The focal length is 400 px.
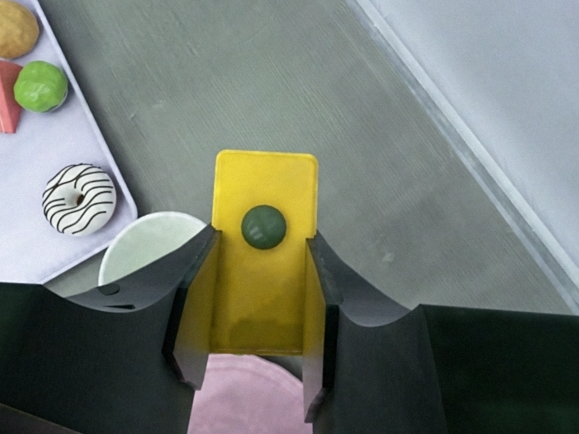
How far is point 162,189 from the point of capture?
384 mm

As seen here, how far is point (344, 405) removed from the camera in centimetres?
7.2

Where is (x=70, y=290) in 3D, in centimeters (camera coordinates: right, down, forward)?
(-20.6, 6.9, 37.7)

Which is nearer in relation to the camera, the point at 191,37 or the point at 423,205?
the point at 423,205

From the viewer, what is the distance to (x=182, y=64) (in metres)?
0.41

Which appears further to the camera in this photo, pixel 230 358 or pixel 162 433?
pixel 230 358

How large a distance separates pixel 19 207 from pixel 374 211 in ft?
1.13

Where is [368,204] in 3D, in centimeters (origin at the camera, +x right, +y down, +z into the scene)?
(7.1, -1.1, 35.8)

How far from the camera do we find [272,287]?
13.2cm

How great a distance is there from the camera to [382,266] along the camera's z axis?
34.7cm

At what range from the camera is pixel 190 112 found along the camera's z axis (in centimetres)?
39.5

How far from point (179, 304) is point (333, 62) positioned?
0.35 m

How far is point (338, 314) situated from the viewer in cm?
8.1

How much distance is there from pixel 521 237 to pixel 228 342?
314 millimetres

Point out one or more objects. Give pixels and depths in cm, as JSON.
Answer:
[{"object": "tan round bun", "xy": [6, 25], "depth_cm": 40.2}]

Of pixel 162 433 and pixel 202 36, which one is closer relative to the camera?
pixel 162 433

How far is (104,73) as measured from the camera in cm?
41.5

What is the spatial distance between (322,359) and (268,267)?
0.05m
